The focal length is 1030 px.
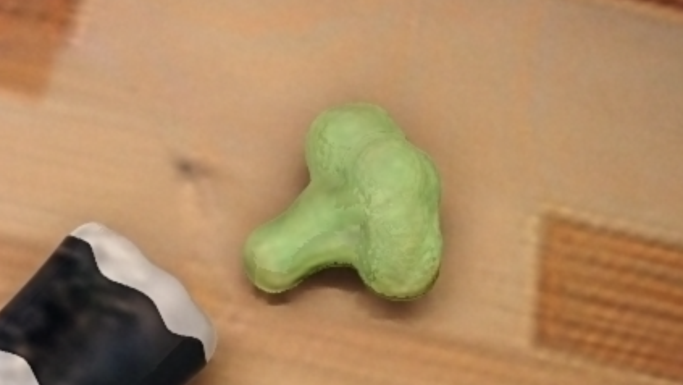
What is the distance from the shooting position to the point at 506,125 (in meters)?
0.23

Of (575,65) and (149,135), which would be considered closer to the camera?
(149,135)

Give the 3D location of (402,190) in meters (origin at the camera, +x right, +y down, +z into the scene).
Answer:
(0.011, 0.000, 0.188)

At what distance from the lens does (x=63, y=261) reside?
0.17 m

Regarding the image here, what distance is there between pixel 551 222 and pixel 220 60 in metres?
0.08

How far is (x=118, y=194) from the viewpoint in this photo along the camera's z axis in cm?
20.9

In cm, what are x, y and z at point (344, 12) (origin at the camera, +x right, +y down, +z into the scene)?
(0.1, -4.1, 23.6)

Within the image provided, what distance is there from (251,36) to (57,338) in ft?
0.30

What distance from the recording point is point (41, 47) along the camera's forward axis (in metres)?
0.22

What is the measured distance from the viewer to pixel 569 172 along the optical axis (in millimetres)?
229

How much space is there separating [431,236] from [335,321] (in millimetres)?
28

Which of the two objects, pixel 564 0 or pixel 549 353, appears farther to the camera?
pixel 564 0

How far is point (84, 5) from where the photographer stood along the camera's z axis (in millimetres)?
224

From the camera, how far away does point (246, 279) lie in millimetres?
206

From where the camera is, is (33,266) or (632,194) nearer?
(33,266)

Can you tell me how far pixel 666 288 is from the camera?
222mm

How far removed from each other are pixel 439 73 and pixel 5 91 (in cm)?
9.5
